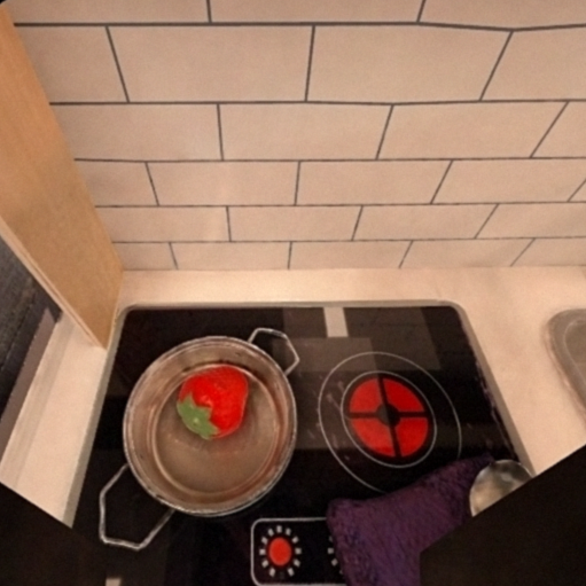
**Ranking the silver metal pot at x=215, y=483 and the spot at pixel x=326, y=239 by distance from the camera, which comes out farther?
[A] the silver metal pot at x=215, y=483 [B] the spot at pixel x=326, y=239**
B

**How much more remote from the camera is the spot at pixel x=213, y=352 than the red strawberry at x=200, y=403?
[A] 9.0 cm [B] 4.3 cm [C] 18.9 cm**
B

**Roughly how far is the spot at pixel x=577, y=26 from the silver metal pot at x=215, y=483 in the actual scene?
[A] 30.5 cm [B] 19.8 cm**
A

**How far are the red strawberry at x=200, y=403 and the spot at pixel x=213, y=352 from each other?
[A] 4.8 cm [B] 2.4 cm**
A

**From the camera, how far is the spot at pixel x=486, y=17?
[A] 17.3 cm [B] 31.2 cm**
A

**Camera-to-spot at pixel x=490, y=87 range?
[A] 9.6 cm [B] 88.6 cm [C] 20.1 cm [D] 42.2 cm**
C

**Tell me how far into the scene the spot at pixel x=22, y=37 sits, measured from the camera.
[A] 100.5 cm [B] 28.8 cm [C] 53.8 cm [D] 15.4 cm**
D

